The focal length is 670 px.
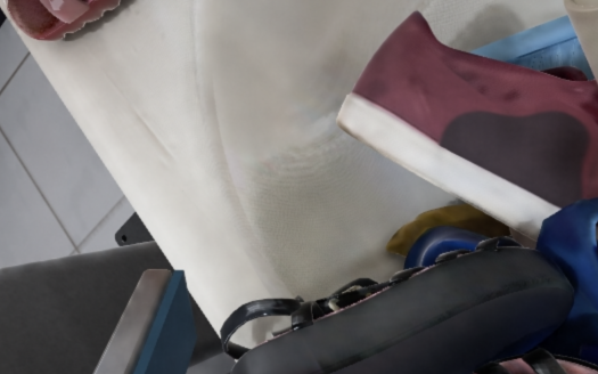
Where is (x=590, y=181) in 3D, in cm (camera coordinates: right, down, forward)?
(14.6, -0.3, 32.3)

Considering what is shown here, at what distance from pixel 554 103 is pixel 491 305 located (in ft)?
0.390

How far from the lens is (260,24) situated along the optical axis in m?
0.427

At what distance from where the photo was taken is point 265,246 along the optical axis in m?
0.395

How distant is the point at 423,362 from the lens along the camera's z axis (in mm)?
301

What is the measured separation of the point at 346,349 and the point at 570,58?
0.771ft

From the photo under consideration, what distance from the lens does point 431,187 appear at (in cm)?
46.8

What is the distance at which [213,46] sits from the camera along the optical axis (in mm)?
404

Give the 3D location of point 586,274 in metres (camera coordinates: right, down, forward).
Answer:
(0.138, 0.042, 0.307)

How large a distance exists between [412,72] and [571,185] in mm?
104

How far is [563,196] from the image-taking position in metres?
0.327

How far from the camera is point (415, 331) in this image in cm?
28.2

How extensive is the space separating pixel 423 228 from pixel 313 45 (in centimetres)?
14.2

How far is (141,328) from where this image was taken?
0.134 m

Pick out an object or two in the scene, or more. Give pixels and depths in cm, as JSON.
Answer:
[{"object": "maroon sneaker", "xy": [475, 122], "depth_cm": 34.9}]
